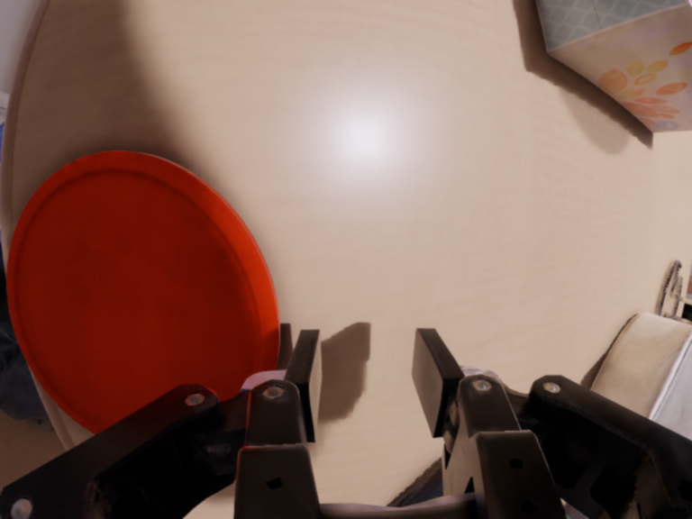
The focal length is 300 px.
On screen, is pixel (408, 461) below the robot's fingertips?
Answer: yes
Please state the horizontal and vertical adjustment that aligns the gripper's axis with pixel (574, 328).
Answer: right: 0.18 metres and down: 0.04 metres
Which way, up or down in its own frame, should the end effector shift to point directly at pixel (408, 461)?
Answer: down
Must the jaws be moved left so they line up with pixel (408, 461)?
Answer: no
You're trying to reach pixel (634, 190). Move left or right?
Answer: right
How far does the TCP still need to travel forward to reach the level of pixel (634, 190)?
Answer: 0.10 metres
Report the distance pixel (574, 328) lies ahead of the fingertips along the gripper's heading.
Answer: 0.08 metres
